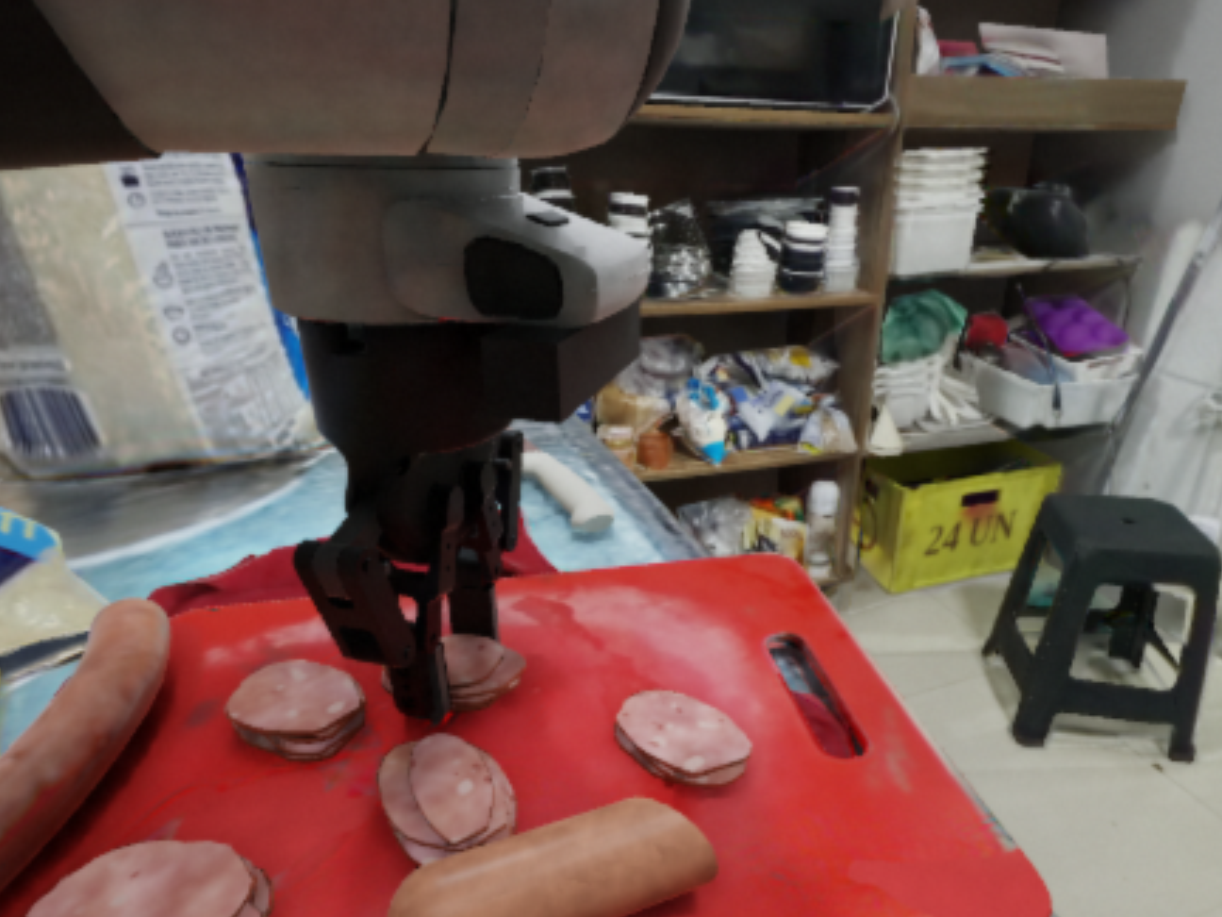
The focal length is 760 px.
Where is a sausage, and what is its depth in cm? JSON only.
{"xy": [572, 890], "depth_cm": 22.5}
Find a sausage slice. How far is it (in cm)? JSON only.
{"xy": [674, 740], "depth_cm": 30.7}
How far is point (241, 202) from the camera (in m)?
0.560
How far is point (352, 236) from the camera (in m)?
0.229
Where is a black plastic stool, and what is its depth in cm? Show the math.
Pixel: (1115, 530)
Edge pixels: (1088, 715), (1117, 495)
Apparent size = √((1117 − 1088)² + (715 − 495)²) = 222 px
True size ≈ 46.5 cm
Distance = focal length × true size ÷ apparent size = 760 × 46.5 ÷ 222 = 159.2 cm
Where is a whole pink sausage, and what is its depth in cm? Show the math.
Pixel: (91, 700)
Edge pixels: (20, 734), (92, 789)
Apparent size = √((92 − 20)² + (789 − 734)²) = 91 px
True size ≈ 3.2 cm
Distance = focal length × true size ÷ apparent size = 760 × 3.2 ÷ 91 = 26.7 cm
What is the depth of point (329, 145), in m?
0.164
